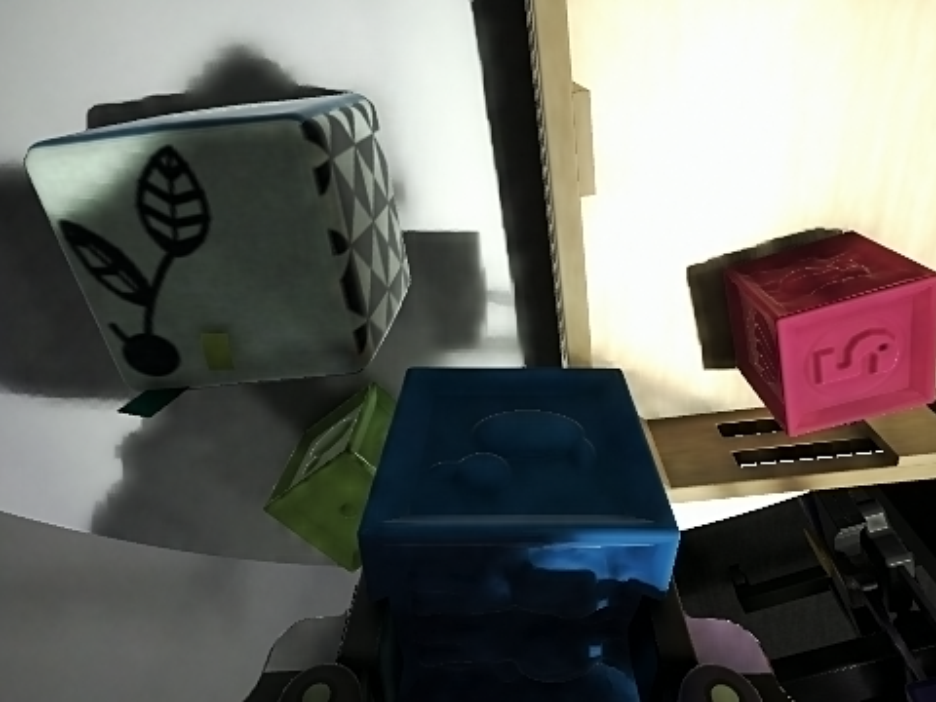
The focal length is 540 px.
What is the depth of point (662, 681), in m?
0.089
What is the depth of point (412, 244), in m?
0.232
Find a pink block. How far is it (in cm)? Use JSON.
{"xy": [804, 322], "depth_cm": 18.8}
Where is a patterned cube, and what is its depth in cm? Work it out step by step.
Position in the image: (256, 188)
Opposite edges: (194, 111), (251, 383)
Size in pixels = √((251 − 194)² + (383 − 111)²) = 278 px
Physical size ≈ 7.9 cm
Depth = focal length × physical size / size in pixels = 540 × 7.9 / 278 = 15.3 cm
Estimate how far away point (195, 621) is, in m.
0.699
